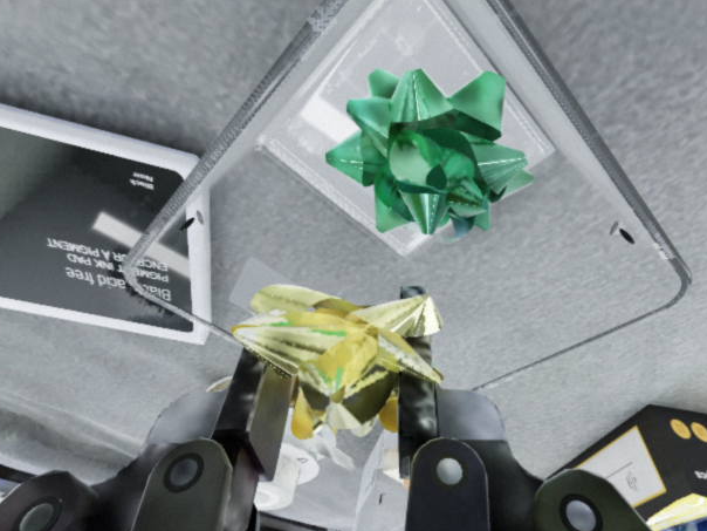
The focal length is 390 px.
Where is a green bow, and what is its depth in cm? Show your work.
Location: (444, 176)
Opposite edges: (327, 150), (526, 160)
Size in pixels = sqrt((526 - 327)^2 + (160 - 150)^2) = 199 px
True size ≈ 6.7 cm
Depth = focal length * true size / size in pixels = 390 * 6.7 / 199 = 13.1 cm
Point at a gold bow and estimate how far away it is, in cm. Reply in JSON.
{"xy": [334, 373], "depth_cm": 6.9}
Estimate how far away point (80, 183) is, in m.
0.148
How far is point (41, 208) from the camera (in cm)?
15.6
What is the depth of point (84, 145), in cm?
13.8
